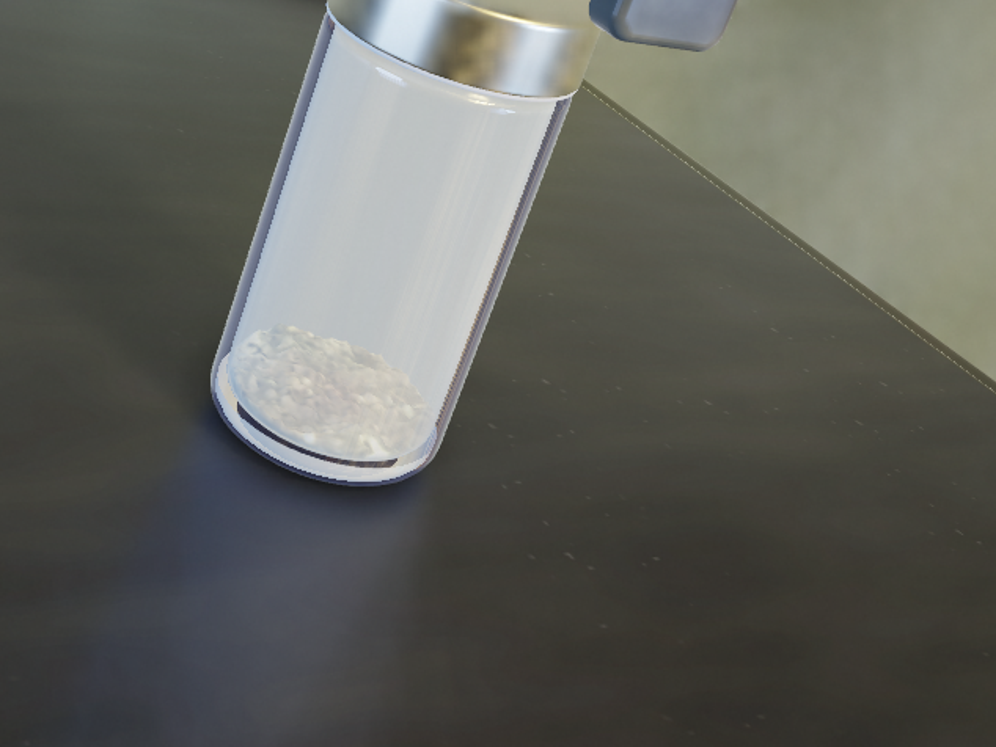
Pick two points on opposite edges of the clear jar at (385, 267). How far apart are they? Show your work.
True size ≈ 4.3 cm
Opposite edges: (257, 223), (493, 305)
Size in pixels = √((493 - 257)² + (305 - 223)²) = 250 px
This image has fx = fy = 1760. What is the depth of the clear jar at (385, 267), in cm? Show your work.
Distance = focal length × true size / size in pixels = 1760 × 4.3 / 250 = 30.3 cm
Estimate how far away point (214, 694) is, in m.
0.25
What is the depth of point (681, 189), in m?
0.51
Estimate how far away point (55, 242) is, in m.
0.36
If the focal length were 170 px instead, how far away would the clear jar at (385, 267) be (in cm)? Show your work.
Distance = focal length × true size / size in pixels = 170 × 4.3 / 250 = 2.9 cm
